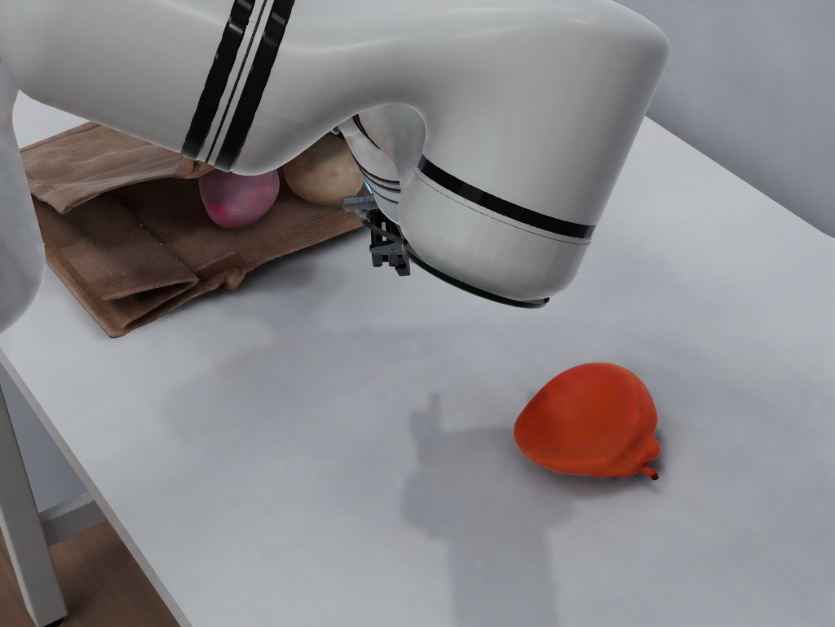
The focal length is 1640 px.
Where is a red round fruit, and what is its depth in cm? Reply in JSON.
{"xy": [593, 428], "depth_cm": 104.4}
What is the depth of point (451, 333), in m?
1.201
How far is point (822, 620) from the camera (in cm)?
96.4
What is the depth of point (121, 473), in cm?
110.7
